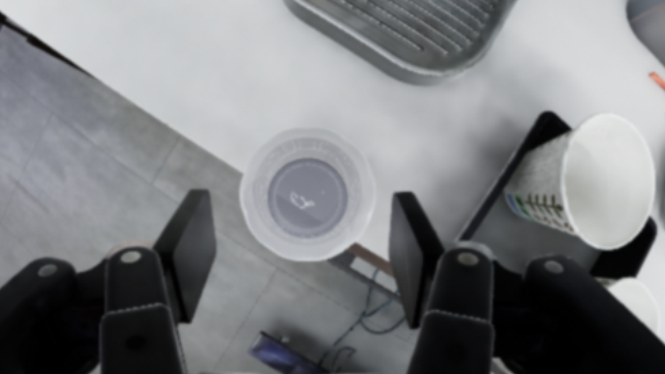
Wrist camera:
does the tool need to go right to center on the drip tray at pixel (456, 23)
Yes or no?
Yes.
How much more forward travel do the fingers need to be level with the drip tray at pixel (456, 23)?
211mm.
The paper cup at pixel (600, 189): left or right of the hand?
Right.
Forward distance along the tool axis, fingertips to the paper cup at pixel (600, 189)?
133mm.
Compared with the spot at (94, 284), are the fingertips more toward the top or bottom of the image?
Top.
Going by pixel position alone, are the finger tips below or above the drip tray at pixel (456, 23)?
Below.
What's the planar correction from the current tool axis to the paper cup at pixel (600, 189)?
233mm to the right and 58mm down.
